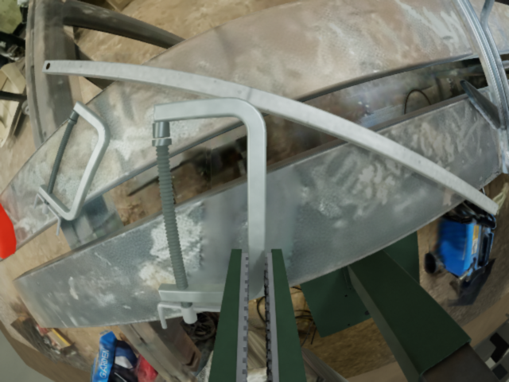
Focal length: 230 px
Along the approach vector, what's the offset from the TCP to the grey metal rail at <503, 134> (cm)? I'd say 8.1 cm.
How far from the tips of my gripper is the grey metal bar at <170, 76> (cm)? Around 13.4 cm to the grey metal bar at <170, 76>.
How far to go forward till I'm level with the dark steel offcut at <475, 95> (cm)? About 9.5 cm.
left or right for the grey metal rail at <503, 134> That's right.
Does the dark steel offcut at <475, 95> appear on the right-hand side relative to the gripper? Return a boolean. True
